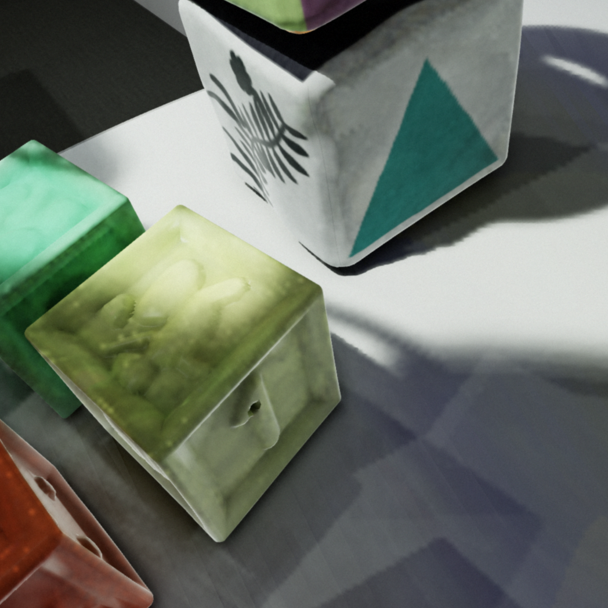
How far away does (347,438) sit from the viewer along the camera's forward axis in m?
0.174

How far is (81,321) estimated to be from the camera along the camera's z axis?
0.148m

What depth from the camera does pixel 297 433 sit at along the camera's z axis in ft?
0.561

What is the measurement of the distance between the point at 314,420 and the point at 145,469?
0.165ft

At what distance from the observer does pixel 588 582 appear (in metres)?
0.144

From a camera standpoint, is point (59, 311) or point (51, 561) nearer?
point (51, 561)

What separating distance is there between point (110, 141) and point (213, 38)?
0.120 meters

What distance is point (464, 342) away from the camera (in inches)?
7.36

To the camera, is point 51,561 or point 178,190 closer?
point 51,561

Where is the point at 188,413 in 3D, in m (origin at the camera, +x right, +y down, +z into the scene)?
(-0.023, 0.022, 0.124)

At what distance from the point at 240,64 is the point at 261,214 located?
0.072 meters

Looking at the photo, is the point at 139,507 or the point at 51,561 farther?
the point at 139,507

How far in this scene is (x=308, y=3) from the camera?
13.3 centimetres

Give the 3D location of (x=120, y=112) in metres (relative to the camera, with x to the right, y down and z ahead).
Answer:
(-0.501, -0.524, 1.641)

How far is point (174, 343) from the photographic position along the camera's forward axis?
0.137 m

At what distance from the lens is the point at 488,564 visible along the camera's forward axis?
15.0cm

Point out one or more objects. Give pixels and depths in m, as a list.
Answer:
- yellow-green building block (220, 329): 0.141 m

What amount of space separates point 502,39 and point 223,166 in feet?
0.402
